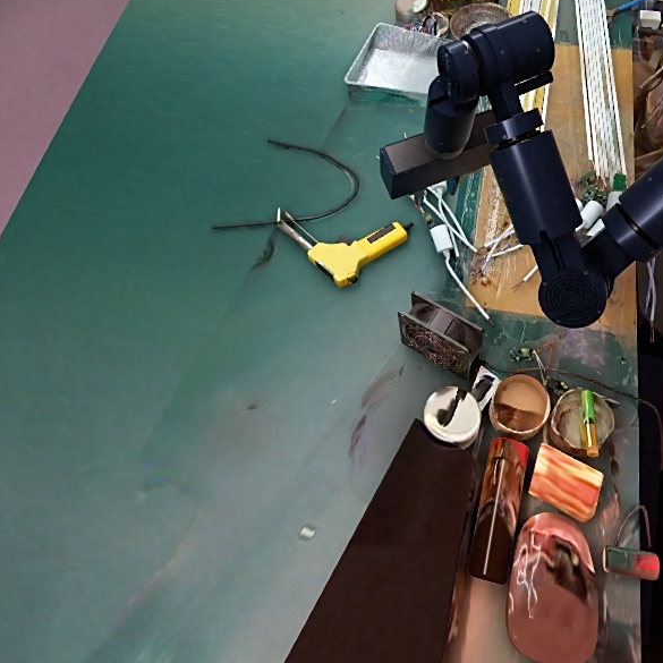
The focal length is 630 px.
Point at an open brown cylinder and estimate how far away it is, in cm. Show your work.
Position in the image: (519, 413)
Endpoints: (493, 393), (546, 420)
Size in pixels = sqrt((546 - 493)^2 + (420 - 393)^2) = 59 px
Physical size ≈ 8.0 cm
Depth = focal length * physical size / size in pixels = 630 * 8.0 / 59 = 85.4 cm
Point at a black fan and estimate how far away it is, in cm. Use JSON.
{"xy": [449, 342], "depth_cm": 86.2}
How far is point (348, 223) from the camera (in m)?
1.097
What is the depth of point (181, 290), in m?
1.052
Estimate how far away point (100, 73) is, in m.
1.313
